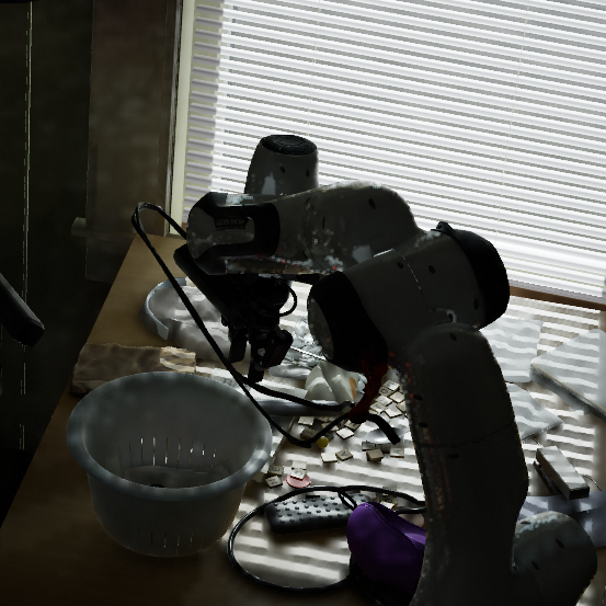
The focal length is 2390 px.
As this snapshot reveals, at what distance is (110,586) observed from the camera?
307.9 centimetres

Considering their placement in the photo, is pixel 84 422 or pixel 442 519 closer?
pixel 442 519

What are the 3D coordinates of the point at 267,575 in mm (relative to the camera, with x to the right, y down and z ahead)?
(-46, 356, 3122)

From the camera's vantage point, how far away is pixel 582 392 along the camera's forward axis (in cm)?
348.3

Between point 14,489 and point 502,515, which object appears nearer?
point 502,515

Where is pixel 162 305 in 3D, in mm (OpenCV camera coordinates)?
(-210, 3, 3576)

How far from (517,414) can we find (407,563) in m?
0.422

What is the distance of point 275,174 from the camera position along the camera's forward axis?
2.903 m

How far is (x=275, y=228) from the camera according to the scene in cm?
267.8

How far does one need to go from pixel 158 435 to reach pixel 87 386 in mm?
223

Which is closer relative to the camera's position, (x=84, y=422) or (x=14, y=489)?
(x=84, y=422)

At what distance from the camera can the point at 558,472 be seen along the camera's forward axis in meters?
3.278

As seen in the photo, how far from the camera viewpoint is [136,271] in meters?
3.684

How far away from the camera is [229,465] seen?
10.488ft

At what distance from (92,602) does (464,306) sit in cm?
79.9

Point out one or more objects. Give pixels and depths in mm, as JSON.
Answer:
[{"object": "black cable", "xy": [352, 576], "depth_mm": 3117}, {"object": "white rectangular slab", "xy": [580, 379], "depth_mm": 3508}, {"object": "large white container", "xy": [175, 418], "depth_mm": 3213}, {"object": "purple pouch", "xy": [399, 541], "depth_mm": 3115}]

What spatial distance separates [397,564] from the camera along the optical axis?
3.097m

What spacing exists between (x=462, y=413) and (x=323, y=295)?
192 millimetres
